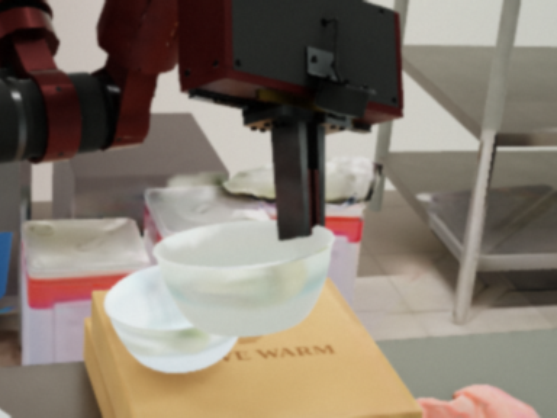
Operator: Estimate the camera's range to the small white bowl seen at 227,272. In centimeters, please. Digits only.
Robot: 68.5
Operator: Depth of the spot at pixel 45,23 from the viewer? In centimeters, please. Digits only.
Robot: 99.5
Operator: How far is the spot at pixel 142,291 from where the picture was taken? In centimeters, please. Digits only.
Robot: 95.0
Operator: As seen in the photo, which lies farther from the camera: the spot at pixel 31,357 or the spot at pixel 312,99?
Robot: spot at pixel 31,357
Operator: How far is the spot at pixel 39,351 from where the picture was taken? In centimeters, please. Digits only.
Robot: 236.2
